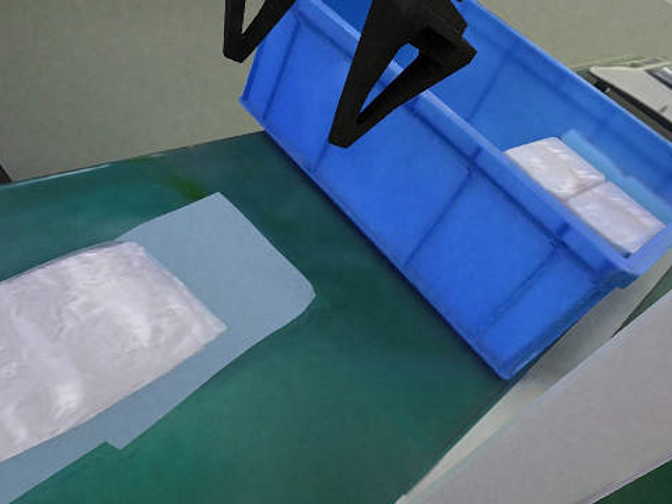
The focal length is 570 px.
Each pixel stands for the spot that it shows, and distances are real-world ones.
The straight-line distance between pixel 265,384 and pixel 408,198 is 10 in.
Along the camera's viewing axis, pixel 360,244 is 24 in out.
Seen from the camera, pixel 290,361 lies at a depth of 18 in.
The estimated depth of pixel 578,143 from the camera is 30 in.
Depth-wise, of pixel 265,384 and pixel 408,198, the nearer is pixel 265,384.
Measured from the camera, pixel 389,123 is 22 in away.
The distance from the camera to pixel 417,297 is 23 in.
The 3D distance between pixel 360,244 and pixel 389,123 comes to 5 in.
